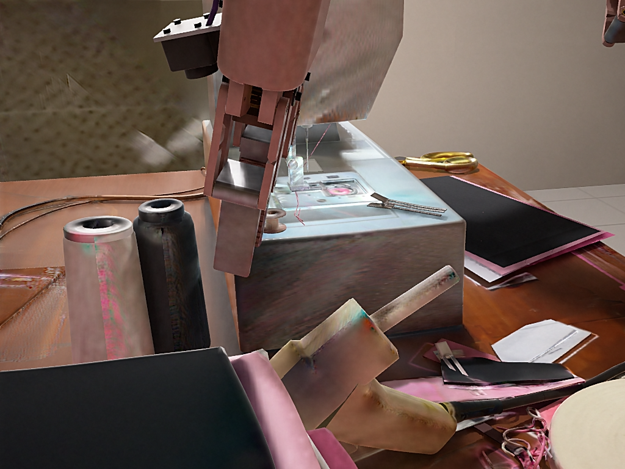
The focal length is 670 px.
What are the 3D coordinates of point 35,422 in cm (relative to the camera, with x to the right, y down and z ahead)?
(-6.4, 4.3, 15.4)

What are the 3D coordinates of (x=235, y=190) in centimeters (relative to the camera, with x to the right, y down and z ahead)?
(-3.7, -2.1, 32.1)

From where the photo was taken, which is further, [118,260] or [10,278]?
[10,278]

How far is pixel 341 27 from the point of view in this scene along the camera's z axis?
437mm

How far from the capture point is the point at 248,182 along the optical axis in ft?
1.07

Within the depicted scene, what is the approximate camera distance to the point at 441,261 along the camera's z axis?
48.0 centimetres

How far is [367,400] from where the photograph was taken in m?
0.32

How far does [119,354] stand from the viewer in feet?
1.34

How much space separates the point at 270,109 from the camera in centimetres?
29.8

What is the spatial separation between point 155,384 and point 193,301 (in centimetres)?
28.0

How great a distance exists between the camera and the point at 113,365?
178 mm

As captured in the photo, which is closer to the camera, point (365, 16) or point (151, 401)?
point (151, 401)

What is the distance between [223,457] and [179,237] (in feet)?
0.98

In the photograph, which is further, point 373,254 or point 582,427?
point 373,254

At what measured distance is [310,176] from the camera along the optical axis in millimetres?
571

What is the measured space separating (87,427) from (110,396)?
0.52 inches

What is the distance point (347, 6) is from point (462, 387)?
255 millimetres
